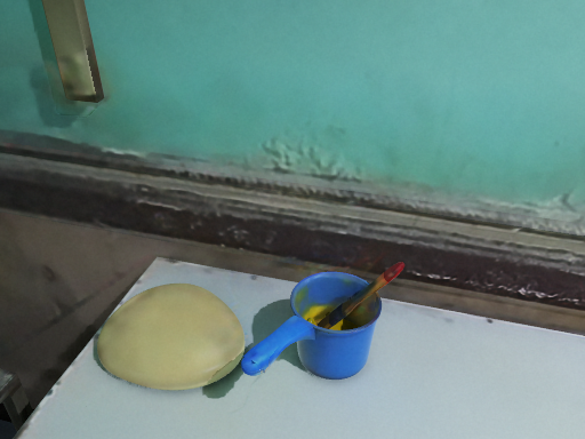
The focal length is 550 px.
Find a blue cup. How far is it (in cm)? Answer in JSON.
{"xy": [342, 341], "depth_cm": 84.1}
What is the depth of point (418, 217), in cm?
97.5
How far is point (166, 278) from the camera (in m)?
1.125
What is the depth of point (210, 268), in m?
1.152
